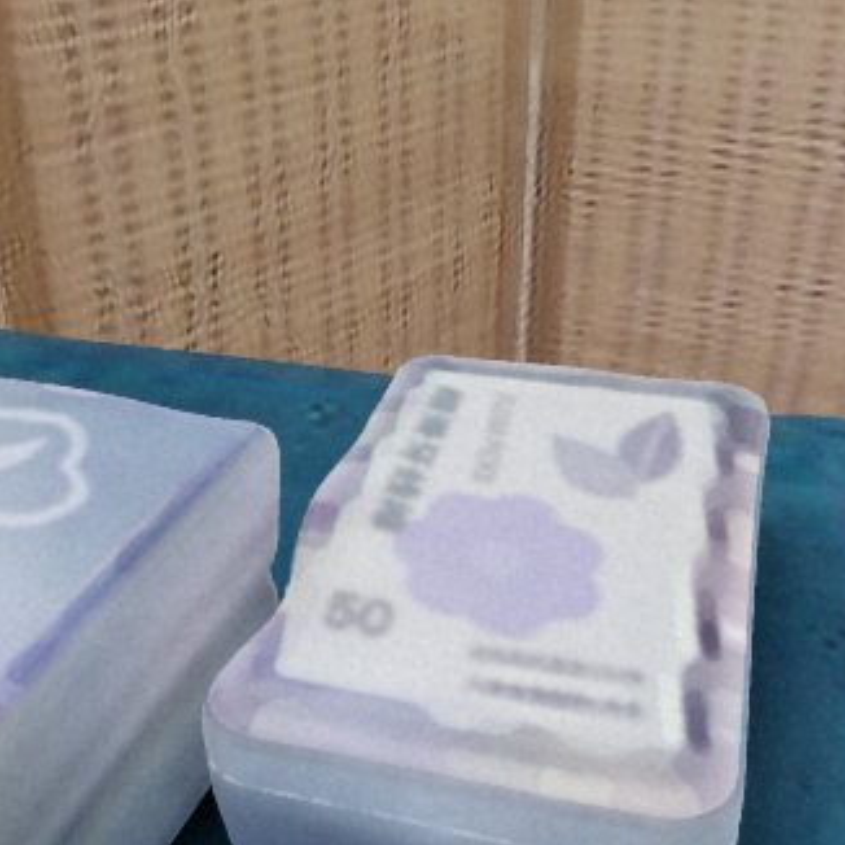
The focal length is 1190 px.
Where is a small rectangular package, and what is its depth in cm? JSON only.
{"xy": [545, 828], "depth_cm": 11.8}
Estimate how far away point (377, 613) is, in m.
0.14
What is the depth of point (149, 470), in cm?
14.0
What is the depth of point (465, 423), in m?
0.18
